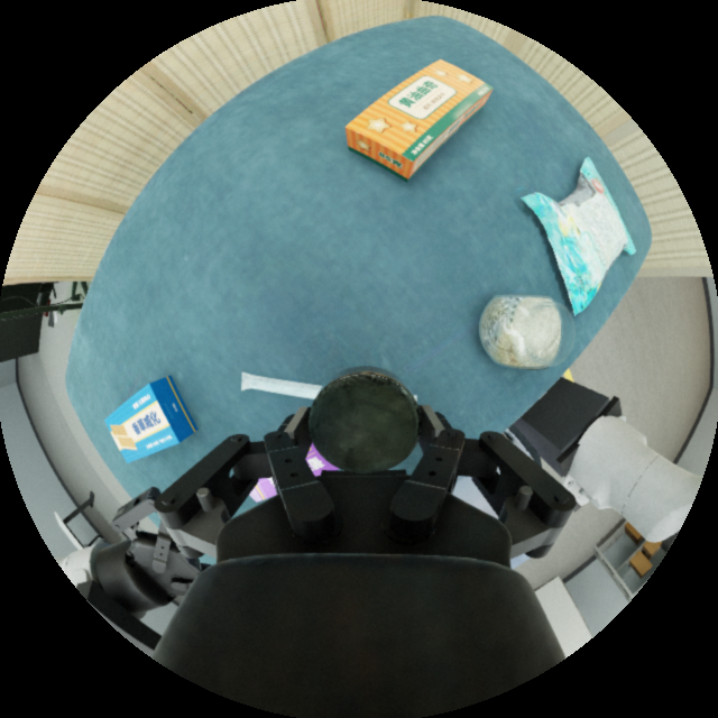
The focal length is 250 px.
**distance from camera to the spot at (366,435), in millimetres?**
That's 138 mm.

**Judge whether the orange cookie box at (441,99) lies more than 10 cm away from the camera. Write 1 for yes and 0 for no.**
1

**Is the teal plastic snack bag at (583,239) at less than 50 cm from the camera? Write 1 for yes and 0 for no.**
1

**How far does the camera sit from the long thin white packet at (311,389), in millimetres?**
About 294 mm from the camera.

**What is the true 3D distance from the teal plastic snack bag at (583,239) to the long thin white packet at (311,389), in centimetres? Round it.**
About 41 cm.

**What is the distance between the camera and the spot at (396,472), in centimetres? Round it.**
8 cm from the camera.

